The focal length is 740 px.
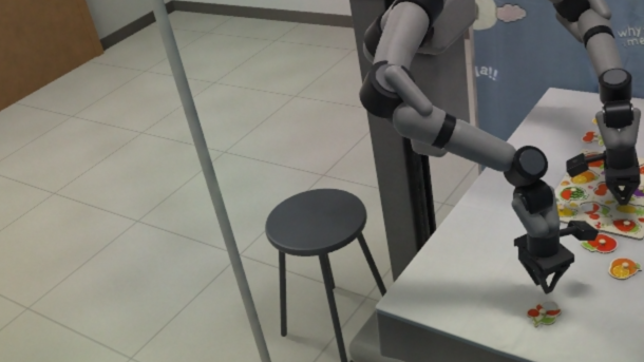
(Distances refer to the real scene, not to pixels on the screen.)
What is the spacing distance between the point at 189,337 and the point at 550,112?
56.82 inches

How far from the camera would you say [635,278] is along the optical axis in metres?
1.459

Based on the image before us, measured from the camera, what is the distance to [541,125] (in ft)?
6.512

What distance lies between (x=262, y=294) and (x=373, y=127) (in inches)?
41.92

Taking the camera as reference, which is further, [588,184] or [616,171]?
[588,184]

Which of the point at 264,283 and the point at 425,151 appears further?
the point at 264,283

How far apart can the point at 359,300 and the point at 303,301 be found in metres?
0.204

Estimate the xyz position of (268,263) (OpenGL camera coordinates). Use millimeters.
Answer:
(-207, -320, -2884)

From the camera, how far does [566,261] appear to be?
133.6 centimetres

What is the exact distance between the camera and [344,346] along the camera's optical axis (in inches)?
92.82

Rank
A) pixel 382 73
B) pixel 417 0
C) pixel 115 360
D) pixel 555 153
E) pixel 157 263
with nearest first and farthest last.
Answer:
pixel 382 73 < pixel 417 0 < pixel 555 153 < pixel 115 360 < pixel 157 263

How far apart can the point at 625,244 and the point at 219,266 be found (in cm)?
173.6

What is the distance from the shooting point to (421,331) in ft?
4.823

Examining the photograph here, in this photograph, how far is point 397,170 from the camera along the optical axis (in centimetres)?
193.5

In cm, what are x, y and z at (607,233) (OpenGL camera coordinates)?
(60.9, -11.3, -158.0)

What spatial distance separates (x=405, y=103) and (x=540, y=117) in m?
0.845

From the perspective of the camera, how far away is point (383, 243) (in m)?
2.865

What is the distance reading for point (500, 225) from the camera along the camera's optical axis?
1665mm

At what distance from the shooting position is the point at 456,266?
1.576 metres

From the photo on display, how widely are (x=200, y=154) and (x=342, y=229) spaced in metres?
0.892

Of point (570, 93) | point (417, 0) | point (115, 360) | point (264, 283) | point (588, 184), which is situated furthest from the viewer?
point (264, 283)

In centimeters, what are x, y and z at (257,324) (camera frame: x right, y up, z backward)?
(-14.3, -31.7, -164.2)

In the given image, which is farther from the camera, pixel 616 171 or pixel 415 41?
pixel 616 171
